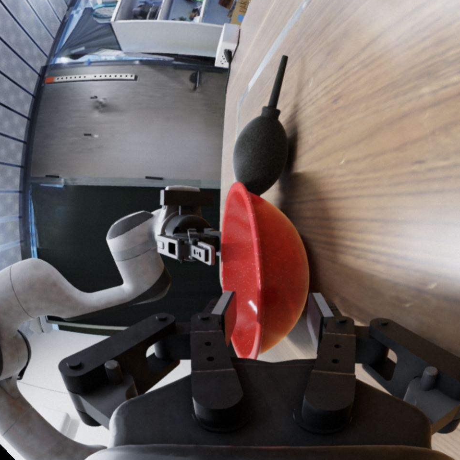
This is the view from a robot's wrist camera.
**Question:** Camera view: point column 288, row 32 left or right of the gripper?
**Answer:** Right.

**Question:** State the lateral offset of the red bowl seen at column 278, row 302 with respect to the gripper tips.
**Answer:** 0.4 centimeters right.

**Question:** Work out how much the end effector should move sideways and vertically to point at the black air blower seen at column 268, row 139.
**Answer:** 0.4 centimeters left; 12.0 centimeters up.

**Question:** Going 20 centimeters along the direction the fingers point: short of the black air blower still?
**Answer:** No.

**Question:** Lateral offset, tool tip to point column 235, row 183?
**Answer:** 3.1 centimeters left.

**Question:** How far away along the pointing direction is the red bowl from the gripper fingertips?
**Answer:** 1.0 centimeters.

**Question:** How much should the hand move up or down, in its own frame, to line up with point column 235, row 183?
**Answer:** 8.1 centimeters up.

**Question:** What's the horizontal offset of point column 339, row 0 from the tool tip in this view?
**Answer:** 5.4 centimeters right.

